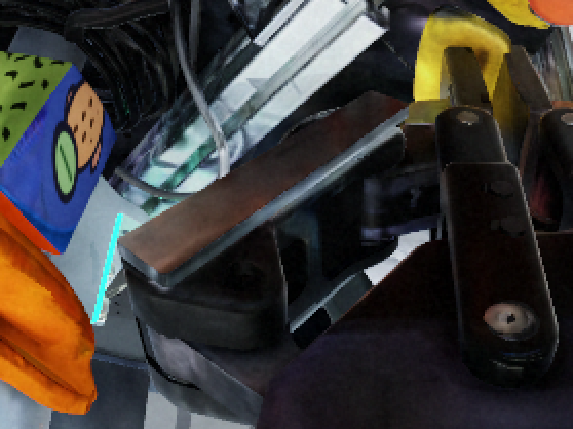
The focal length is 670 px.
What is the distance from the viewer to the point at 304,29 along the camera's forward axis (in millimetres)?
302

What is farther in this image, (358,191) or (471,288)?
(358,191)

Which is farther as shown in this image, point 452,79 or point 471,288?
point 452,79

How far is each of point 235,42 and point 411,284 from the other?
28.4 cm

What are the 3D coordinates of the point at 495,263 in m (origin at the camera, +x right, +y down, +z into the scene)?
(0.027, 0.007, 0.084)

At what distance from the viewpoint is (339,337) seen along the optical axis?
8.4 cm

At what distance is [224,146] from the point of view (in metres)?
0.346

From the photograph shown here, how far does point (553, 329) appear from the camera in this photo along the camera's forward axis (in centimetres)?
7.5

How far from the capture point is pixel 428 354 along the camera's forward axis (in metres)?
0.080

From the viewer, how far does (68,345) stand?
30.6cm

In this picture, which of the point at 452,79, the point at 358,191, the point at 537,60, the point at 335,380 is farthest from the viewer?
the point at 537,60

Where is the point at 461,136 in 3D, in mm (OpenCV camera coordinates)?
(31, -14, 117)

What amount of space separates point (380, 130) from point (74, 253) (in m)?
0.321

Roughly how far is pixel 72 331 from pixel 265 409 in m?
0.245

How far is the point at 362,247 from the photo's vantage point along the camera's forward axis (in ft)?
0.423

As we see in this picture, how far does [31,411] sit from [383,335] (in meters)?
0.322

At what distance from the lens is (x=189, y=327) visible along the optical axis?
90 millimetres
